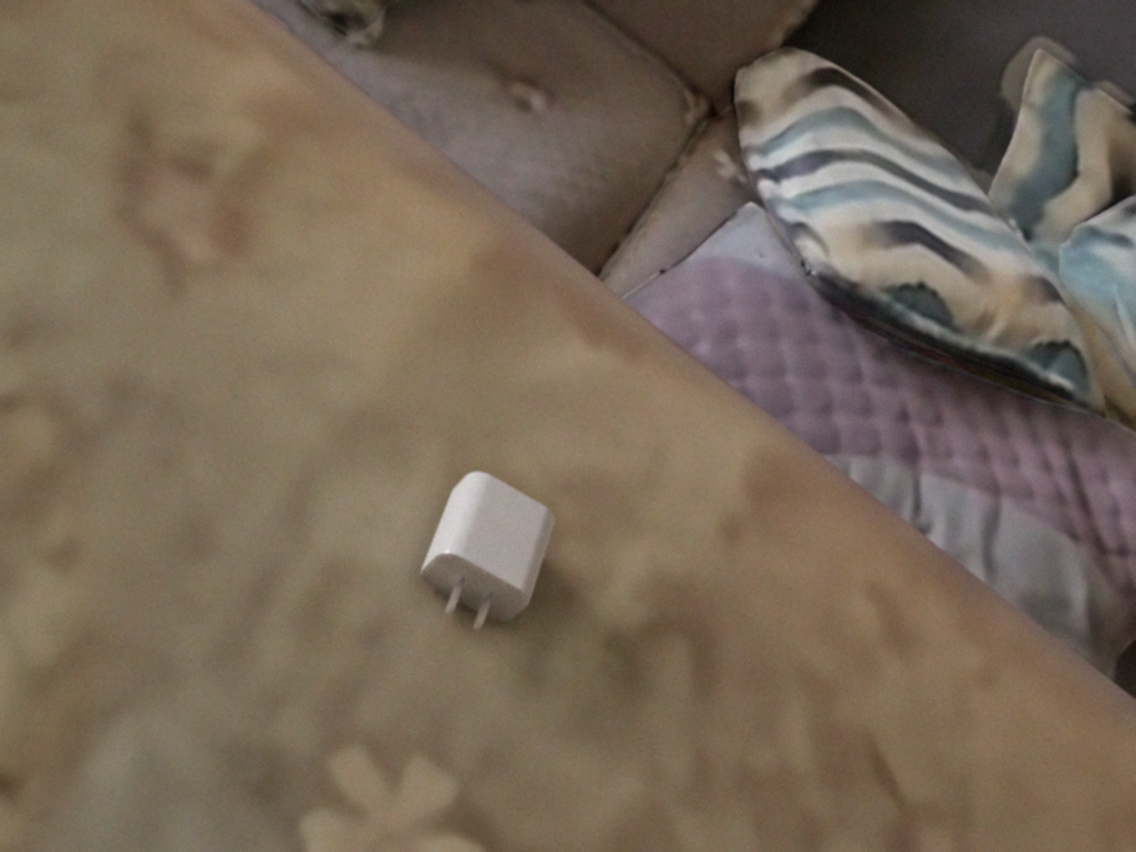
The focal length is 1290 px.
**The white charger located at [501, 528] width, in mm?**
43

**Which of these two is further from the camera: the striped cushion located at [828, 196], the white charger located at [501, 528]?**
striped cushion

